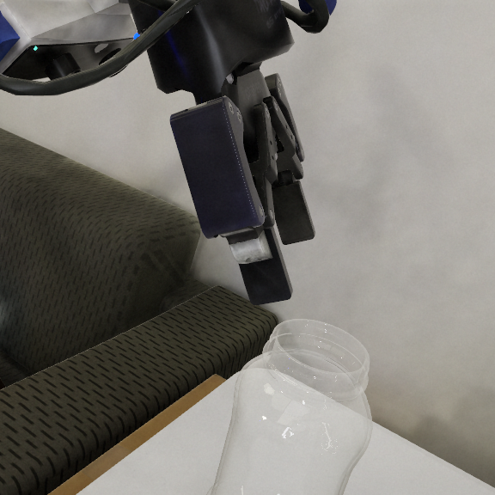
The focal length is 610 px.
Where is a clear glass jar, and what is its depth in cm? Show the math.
Position in the image: (311, 372)
Edges: (233, 400), (371, 436)
Span in pixels = √((371 − 233)² + (436 − 400)²) = 143 px
Real span ≈ 8.2 cm
Depth = focal length × real span / span in pixels = 610 × 8.2 / 143 = 35.0 cm
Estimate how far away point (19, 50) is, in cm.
27.3
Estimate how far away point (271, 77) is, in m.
0.37
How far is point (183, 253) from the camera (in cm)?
86.0
